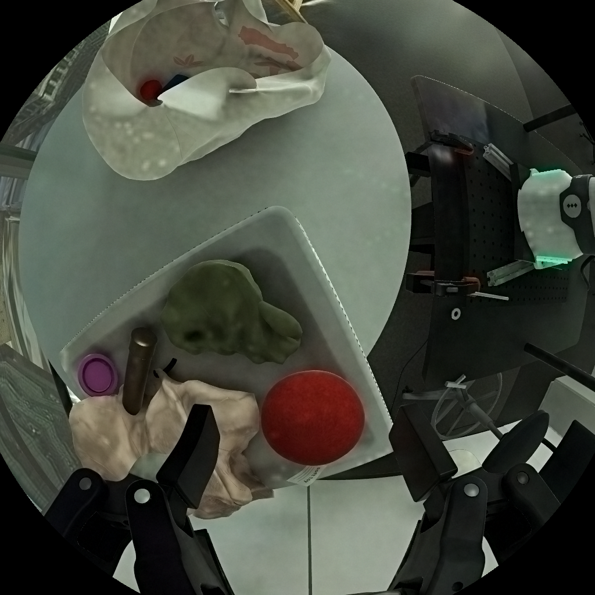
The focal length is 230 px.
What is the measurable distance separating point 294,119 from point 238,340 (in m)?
0.322

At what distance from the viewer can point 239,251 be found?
5.99 inches

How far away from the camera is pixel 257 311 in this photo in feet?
0.457

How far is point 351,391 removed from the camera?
140 mm

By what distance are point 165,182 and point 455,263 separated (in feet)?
1.600

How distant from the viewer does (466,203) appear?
28.7 centimetres

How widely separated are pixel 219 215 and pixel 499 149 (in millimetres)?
553

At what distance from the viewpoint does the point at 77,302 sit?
334mm

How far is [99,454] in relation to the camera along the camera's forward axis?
121 millimetres

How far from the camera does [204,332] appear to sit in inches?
5.84

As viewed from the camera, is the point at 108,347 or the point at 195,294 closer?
the point at 195,294

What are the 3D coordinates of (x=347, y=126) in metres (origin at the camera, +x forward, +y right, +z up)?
(0.275, 0.074, 0.256)

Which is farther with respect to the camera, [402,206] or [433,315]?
[433,315]

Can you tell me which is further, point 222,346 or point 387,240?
point 387,240

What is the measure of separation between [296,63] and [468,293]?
0.452 m

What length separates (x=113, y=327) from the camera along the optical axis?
0.165 m

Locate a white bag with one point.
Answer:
(148, 140)

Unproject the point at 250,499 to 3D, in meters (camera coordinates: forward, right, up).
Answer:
(0.139, -0.040, -0.170)
